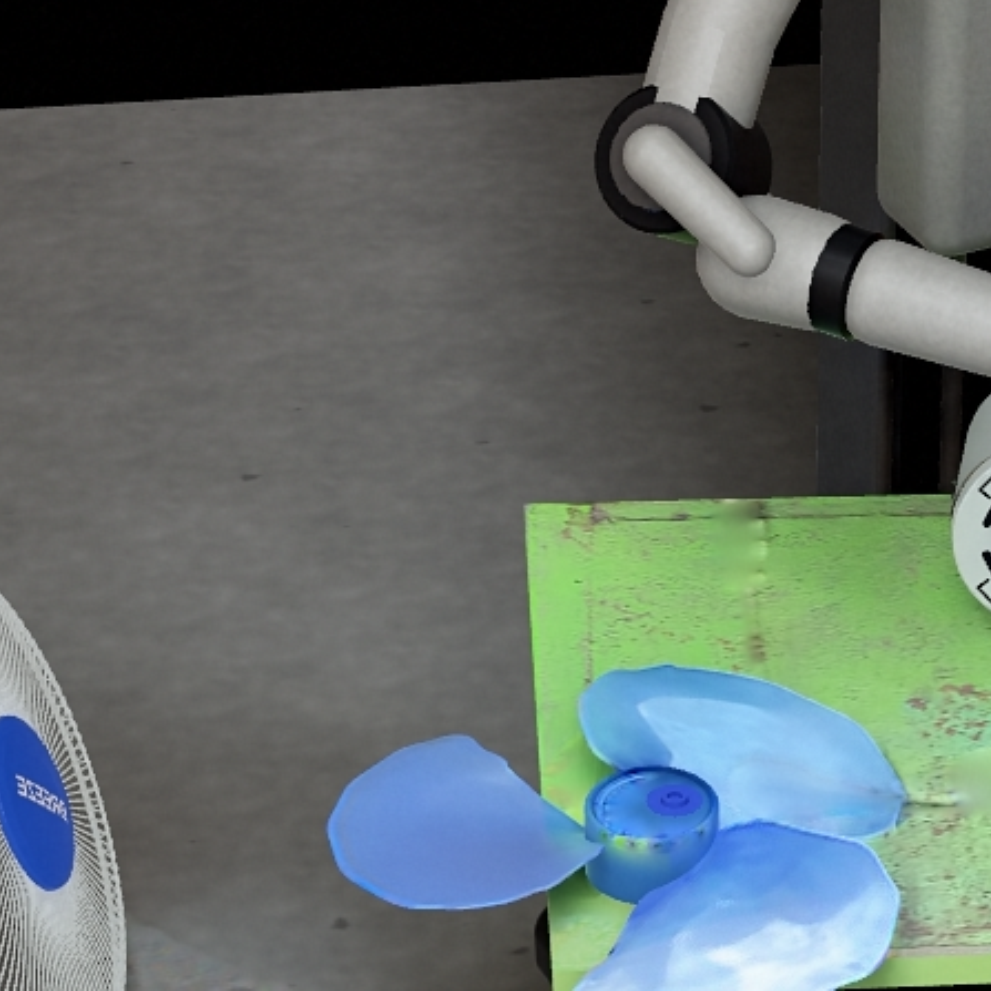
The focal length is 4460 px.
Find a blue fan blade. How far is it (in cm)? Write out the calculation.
Location: (741, 898)
Opposite edges: (328, 826), (895, 826)
Size in the image = 895 - 328 = 567 px
True size: about 32.2 cm
Depth = focal length * true size / size in the image = 4460 * 32.2 / 567 = 253.3 cm
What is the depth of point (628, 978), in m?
2.422
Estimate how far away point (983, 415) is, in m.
2.806
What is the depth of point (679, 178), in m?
2.526
